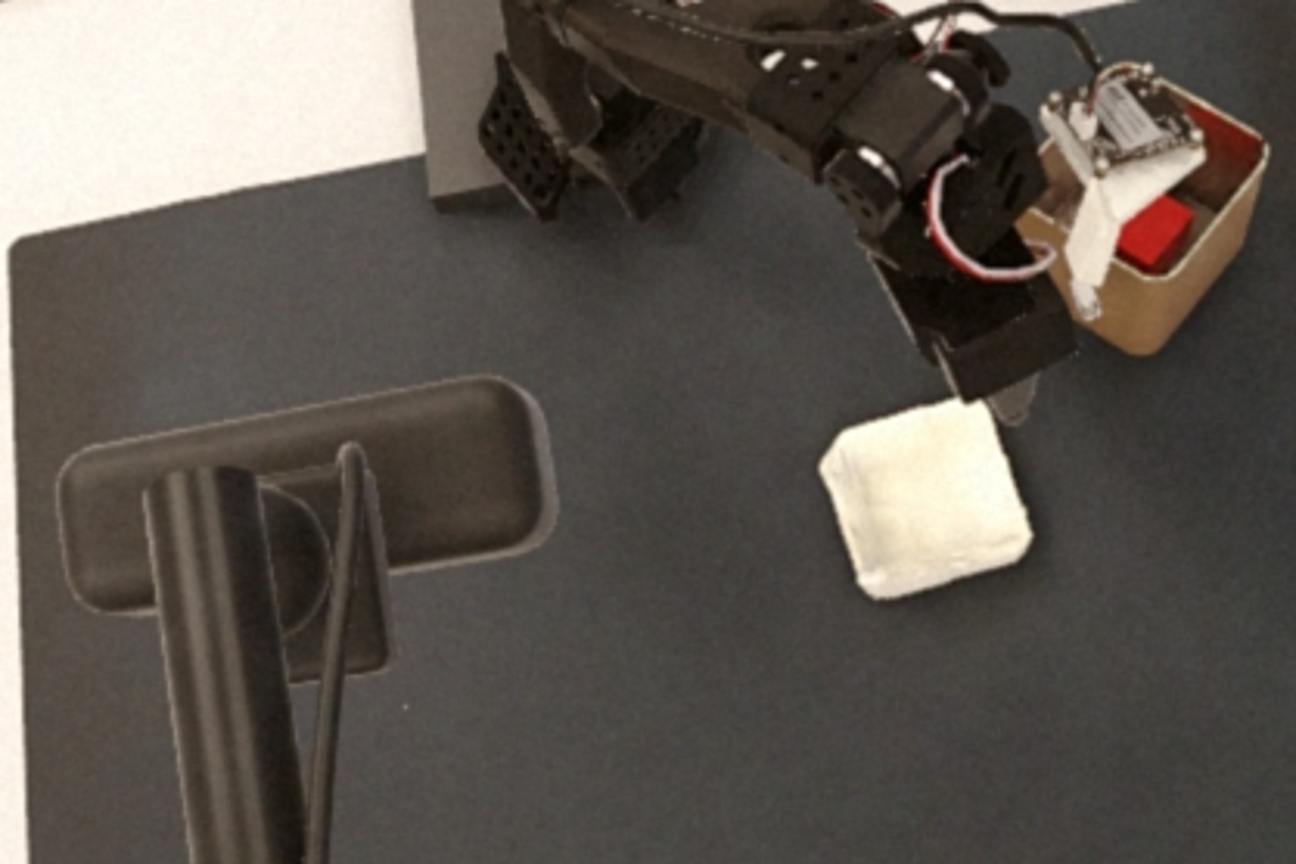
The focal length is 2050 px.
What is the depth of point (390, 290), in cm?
97.7
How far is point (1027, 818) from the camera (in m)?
0.832
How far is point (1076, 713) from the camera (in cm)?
84.0
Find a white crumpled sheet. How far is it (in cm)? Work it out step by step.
Position in the image: (909, 495)
Opposite edges: (842, 525), (1006, 470)
Apparent span = √((1006 − 842)² + (525 − 470)²) = 173 px
Real span ≈ 7.2 cm
Distance from the camera = focal length × real span ÷ apparent span = 2050 × 7.2 ÷ 173 = 85.3 cm
